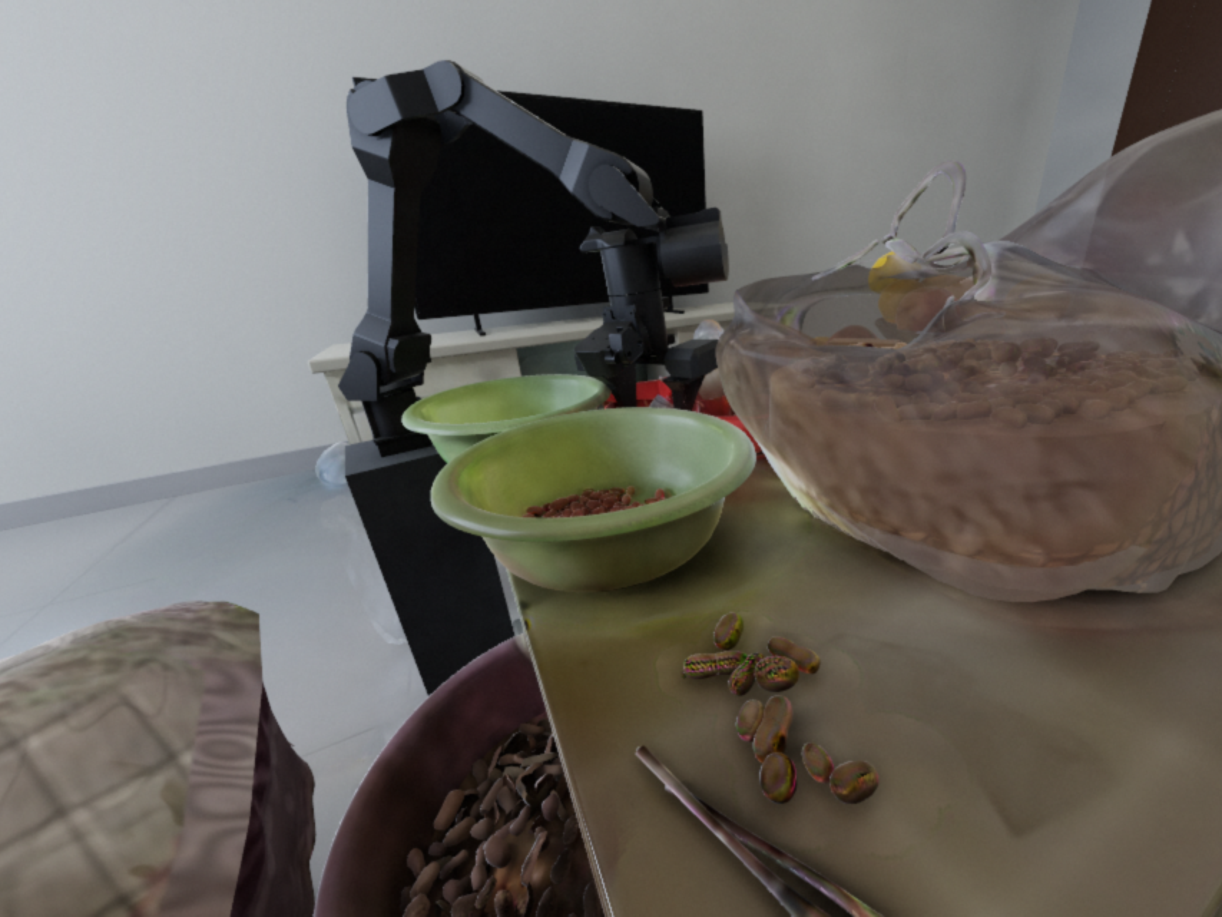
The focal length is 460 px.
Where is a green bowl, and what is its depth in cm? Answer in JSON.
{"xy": [494, 495], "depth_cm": 38.3}
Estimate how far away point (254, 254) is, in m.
1.57
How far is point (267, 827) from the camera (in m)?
0.42
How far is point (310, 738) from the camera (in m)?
0.73
